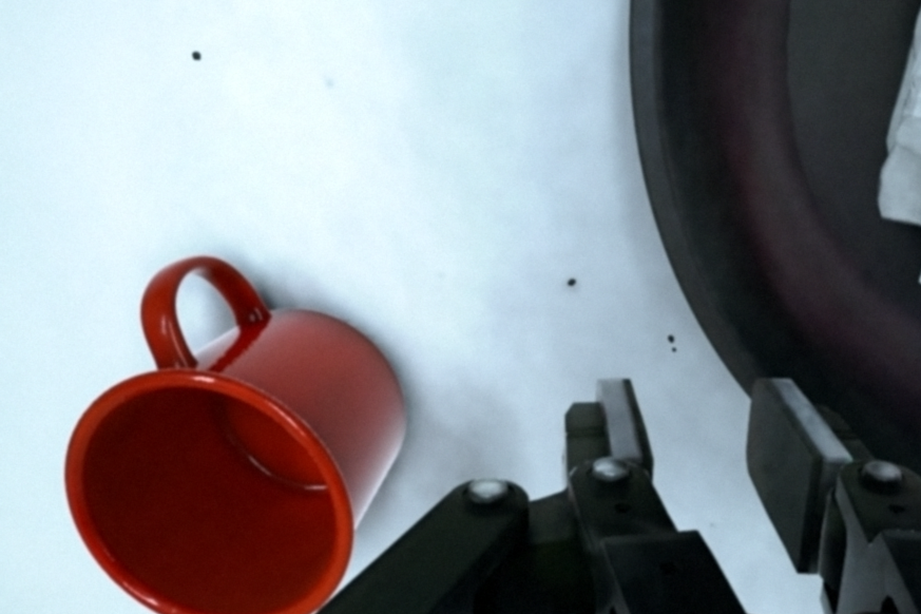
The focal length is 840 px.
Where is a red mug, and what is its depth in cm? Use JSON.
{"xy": [207, 436], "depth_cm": 32.3}
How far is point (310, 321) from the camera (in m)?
0.299
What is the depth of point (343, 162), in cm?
29.3
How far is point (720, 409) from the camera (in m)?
0.305
